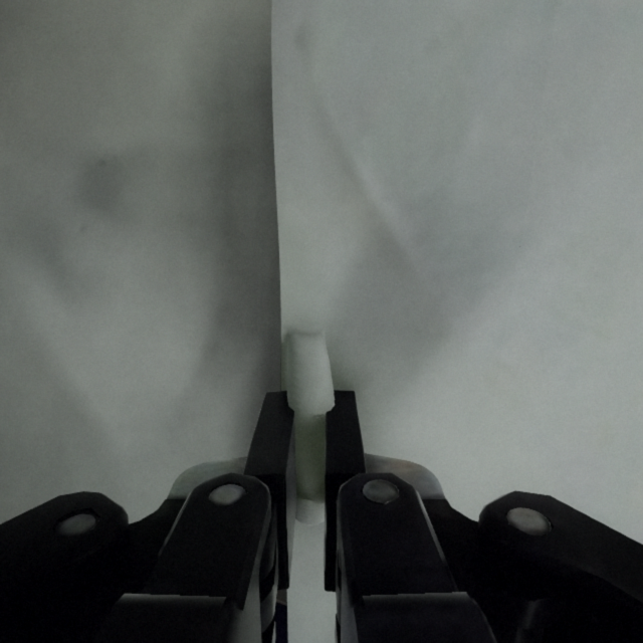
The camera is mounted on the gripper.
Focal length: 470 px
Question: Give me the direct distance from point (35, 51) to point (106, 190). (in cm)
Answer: 3.8 centimetres

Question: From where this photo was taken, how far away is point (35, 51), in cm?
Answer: 12.4 centimetres

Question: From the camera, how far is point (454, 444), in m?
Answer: 0.114 metres

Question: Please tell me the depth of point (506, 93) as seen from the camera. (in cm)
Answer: 8.7 centimetres

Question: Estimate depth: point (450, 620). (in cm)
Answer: 4.1 centimetres

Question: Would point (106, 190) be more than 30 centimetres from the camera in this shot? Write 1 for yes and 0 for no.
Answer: 0

